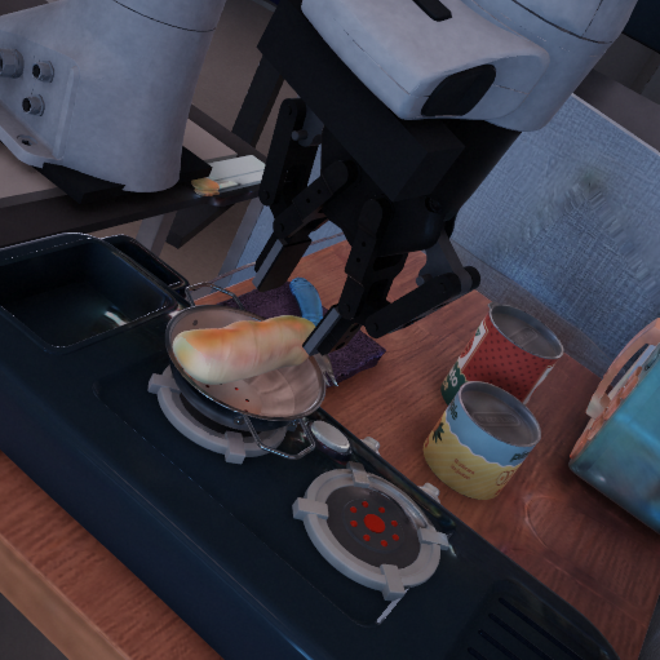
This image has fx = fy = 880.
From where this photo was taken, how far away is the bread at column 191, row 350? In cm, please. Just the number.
46.2
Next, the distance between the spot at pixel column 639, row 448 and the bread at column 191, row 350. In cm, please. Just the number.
36.2
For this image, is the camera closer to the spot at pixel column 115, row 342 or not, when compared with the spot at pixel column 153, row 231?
Yes
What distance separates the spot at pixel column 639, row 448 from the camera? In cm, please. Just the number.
64.9
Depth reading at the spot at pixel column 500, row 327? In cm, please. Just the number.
69.1
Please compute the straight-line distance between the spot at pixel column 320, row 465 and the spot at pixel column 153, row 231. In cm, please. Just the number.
57.1
